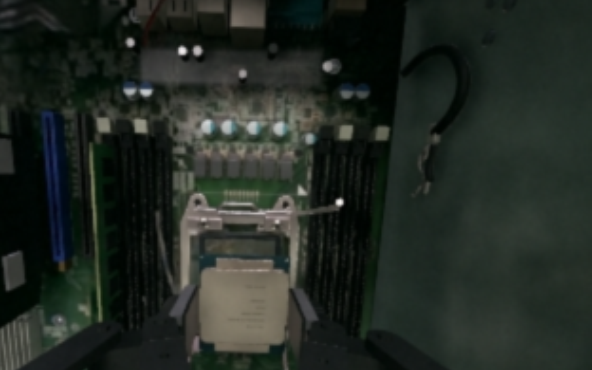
Give me the depth of the silver cpu at pixel column 259, row 293. Give it in metres. Use a full sentence.

The depth of the silver cpu at pixel column 259, row 293 is 0.144 m.

Which is farther away in this picture, the memory module at pixel column 103, row 188 or pixel column 526, row 23? Use a full sentence.

Of the memory module at pixel column 103, row 188 and pixel column 526, row 23, the camera is farther from the memory module at pixel column 103, row 188.

depth from camera for pixel column 532, row 73
Give it in metres. Use a full sentence.

The distance between the lens and pixel column 532, row 73 is 0.124 m.

I need to know: is pixel column 585, row 95 nearer the camera than pixel column 71, row 230 is? Return a boolean.

true

distance from camera to pixel column 469, row 236? Give it in metres. Tell me briefly.

Pixel column 469, row 236 is at a depth of 0.140 m.

